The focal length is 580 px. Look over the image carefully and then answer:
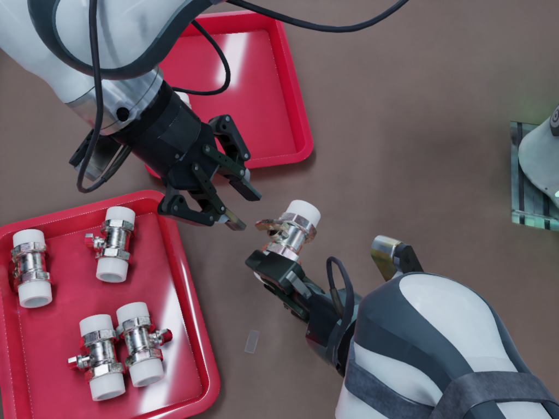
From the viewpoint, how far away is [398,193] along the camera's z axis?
0.931 m

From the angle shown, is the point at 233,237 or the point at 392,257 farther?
the point at 233,237

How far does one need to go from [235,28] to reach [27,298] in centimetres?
59.3

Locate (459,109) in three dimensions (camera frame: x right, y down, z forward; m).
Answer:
(0.314, -0.174, 1.018)

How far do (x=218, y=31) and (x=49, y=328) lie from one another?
1.939 ft

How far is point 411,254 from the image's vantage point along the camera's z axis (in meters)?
0.550

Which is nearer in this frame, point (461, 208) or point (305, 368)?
point (305, 368)

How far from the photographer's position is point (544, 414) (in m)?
0.303

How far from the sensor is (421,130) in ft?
3.257

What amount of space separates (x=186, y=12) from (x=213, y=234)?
50.8 cm

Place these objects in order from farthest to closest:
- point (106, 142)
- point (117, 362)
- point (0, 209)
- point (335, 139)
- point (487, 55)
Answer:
point (487, 55)
point (335, 139)
point (0, 209)
point (117, 362)
point (106, 142)

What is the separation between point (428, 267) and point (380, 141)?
233 millimetres

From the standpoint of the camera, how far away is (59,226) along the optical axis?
848mm

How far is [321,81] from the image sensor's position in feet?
3.379

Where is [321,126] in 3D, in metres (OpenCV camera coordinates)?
(0.071, -0.140, 0.984)

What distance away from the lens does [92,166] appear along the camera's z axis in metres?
0.612

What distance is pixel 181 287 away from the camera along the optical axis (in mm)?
808
